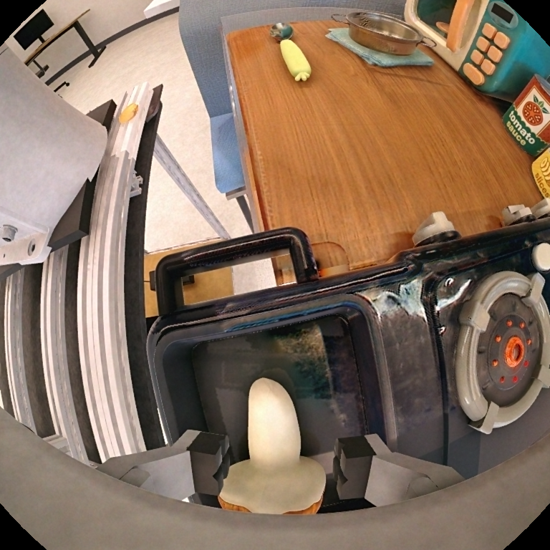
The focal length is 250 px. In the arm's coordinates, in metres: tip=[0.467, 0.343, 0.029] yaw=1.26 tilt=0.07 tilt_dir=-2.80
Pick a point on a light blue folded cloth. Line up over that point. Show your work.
Light blue folded cloth: pixel (377, 59)
Going straight down, the gripper lands at: (284, 430)
Gap right in the image ~ 0.103 m
Gap up in the image ~ 0.326 m
Image right, in the arm's axes = (cos(yaw), sin(yaw)) = (cos(1.26), sin(1.26)) = (0.306, 0.952)
Image up, in the arm's axes = (-sin(yaw), cos(yaw)) = (-0.952, 0.306)
Move = gap right * image right + gap up * image up = 0.103 * (0.306, 0.952) + 0.326 * (-0.952, 0.306) = (-0.279, 0.198) m
Goal = tip + move = (0.467, 0.343) + (-0.279, 0.198) = (0.188, 0.541) m
Length of the move = sqrt((-0.279)**2 + 0.198**2) = 0.342 m
Lined up to begin with (within 0.02 m)? 0.342 >= 0.02, so no
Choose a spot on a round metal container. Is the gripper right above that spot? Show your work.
Round metal container: pixel (397, 39)
Going straight down, the gripper lands at: (284, 430)
Gap right in the image ~ 0.125 m
Gap up in the image ~ 0.337 m
Image right, in the arm's axes = (cos(yaw), sin(yaw)) = (cos(1.26), sin(1.26)) = (0.306, 0.952)
Image up, in the arm's axes = (-sin(yaw), cos(yaw)) = (-0.952, 0.306)
Move = gap right * image right + gap up * image up = 0.125 * (0.306, 0.952) + 0.337 * (-0.952, 0.306) = (-0.283, 0.222) m
Goal = tip + move = (0.467, 0.343) + (-0.283, 0.222) = (0.184, 0.565) m
Length of the move = sqrt((-0.283)**2 + 0.222**2) = 0.360 m
Lined up (within 0.02 m)? 0.360 >= 0.02, so no
